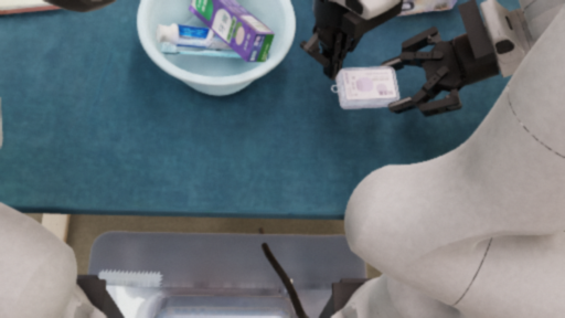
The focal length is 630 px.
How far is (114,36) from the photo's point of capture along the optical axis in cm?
109.9

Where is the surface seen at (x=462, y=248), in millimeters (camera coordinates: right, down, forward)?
(155, 77, 539)

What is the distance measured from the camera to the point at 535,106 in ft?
1.416

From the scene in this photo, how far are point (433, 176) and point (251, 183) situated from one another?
0.480 m

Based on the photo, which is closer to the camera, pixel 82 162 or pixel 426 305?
pixel 426 305

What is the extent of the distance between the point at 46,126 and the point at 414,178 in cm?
67.1

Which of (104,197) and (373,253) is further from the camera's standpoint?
(104,197)

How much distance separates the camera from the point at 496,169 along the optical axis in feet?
1.567

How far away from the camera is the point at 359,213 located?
0.588 meters

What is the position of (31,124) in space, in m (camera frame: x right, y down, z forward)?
(-0.405, -0.056, 1.010)

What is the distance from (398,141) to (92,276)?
1.741 feet

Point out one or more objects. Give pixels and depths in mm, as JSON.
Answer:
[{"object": "light blue toothbrush", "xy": [171, 49], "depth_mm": 1016}]

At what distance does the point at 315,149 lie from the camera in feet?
3.380

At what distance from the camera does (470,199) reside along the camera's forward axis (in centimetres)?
50.6

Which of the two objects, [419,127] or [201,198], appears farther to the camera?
[419,127]

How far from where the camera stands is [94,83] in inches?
41.48

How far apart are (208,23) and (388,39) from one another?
1.088 ft

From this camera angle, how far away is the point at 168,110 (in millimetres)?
1041
